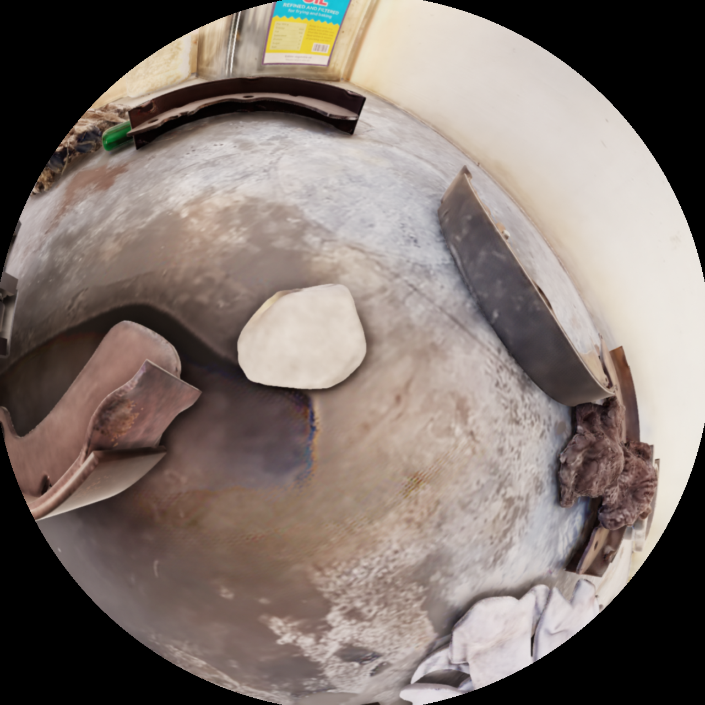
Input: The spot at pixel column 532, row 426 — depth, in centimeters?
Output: 11.0
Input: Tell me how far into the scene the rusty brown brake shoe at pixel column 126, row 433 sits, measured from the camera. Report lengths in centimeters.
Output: 3.8
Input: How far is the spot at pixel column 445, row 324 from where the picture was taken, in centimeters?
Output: 11.3
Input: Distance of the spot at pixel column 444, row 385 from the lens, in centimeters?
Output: 10.2
